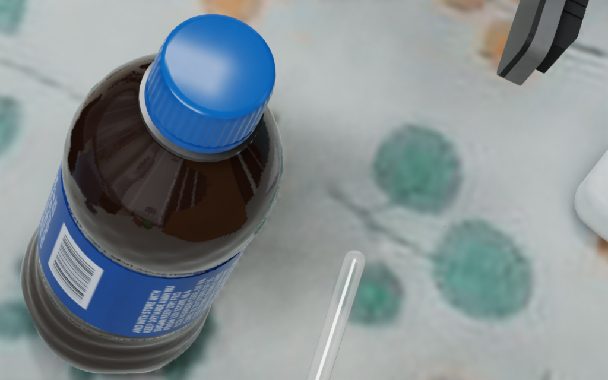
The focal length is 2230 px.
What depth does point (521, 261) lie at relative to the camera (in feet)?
2.381

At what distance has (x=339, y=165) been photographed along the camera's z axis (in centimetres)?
72.3

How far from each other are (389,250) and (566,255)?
0.060 meters

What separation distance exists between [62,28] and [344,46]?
0.094m

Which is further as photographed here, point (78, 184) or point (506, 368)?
point (506, 368)

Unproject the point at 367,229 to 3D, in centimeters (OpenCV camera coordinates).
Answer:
(2.1, 1.3, 71.7)

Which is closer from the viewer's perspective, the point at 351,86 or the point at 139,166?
the point at 139,166

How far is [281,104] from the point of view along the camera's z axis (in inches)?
28.63

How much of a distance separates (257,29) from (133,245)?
17.7 cm

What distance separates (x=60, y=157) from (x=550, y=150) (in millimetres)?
166

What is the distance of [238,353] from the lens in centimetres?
68.8

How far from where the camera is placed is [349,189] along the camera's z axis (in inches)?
28.37

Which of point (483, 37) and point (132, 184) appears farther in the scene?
point (483, 37)

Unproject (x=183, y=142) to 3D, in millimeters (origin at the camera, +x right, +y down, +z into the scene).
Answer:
(-30, -12, 548)

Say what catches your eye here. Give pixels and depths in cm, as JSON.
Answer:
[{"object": "cola bottle", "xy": [138, 203], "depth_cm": 56.5}, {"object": "clear thin stick", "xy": [329, 347], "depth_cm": 68.9}]

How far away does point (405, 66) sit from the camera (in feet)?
2.443

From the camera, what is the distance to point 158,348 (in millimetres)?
651

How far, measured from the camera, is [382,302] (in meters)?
0.707
